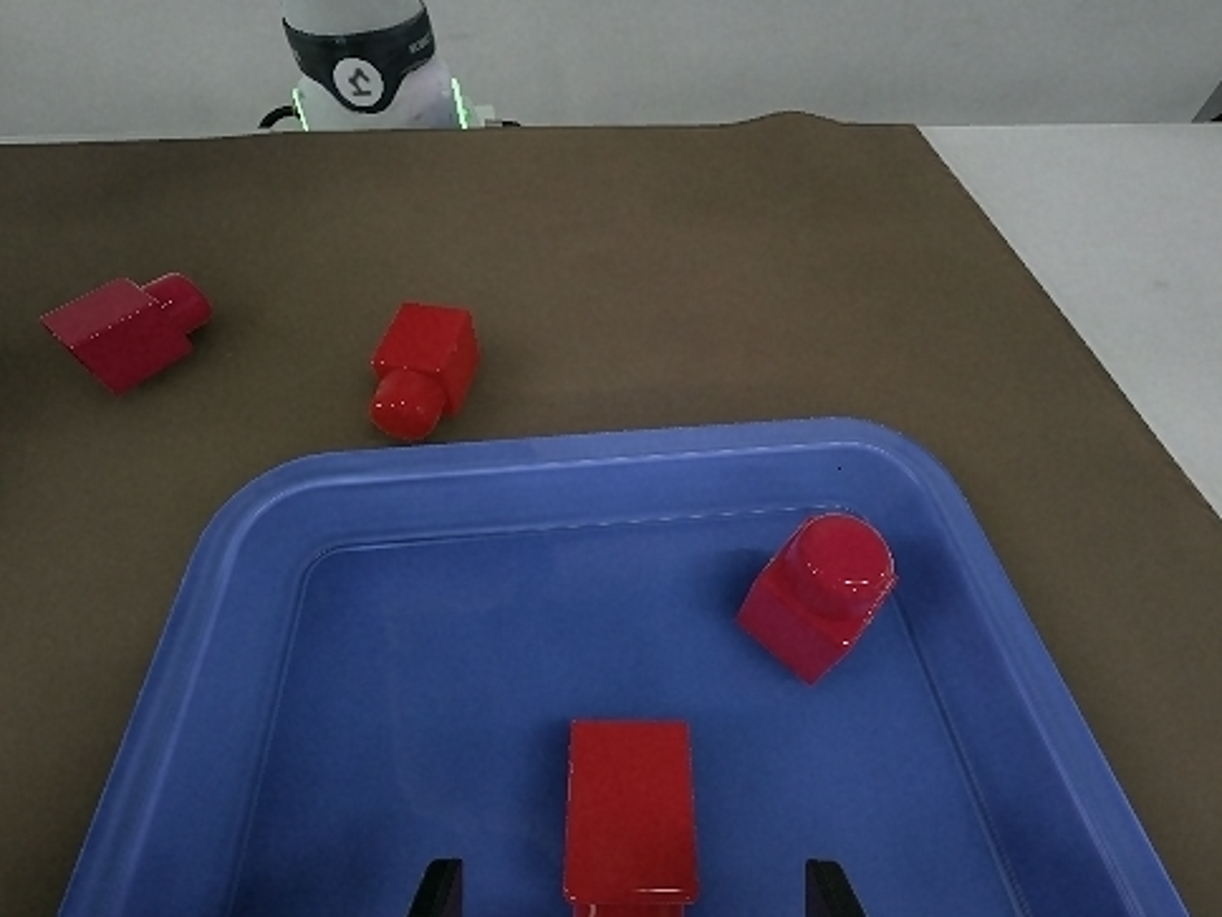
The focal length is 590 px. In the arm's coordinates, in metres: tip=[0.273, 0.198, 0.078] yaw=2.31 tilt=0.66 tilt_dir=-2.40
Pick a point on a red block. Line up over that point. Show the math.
Red block: at (619, 910)
Going straight down, the gripper lands at: (631, 883)
Error right in the picture ≈ -0.003 m
Error up in the picture ≈ -0.004 m
Picture right, in the arm's axes = (cos(yaw), sin(yaw)) = (cos(2.31), sin(2.31)) = (-0.674, 0.739)
Picture up, in the arm's axes = (-sin(yaw), cos(yaw)) = (-0.739, -0.674)
Move = error right * picture right + error up * picture up = -0.003 * (-0.674, 0.739) + (-0.004) * (-0.739, -0.674) = (0.005, 0.000) m
Target = tip + move = (0.273, 0.198) + (0.005, 0.000) = (0.278, 0.198) m
Length of the move = sqrt(0.005^2 + 0.000^2) = 0.005 m
Lined up to begin with (within 0.02 m)? 0.005 < 0.02, so yes
